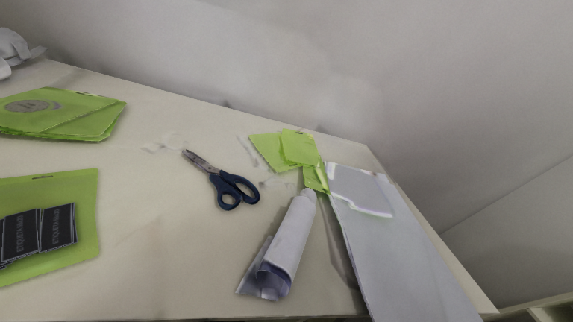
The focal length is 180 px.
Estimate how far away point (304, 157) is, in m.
0.469
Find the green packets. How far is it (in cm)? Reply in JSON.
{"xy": [87, 121], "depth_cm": 33.0}
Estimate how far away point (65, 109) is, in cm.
33.0
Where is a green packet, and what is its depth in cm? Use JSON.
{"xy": [64, 105], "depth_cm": 33.6}
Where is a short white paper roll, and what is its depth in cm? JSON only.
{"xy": [291, 241], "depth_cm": 24.9}
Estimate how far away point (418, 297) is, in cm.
29.4
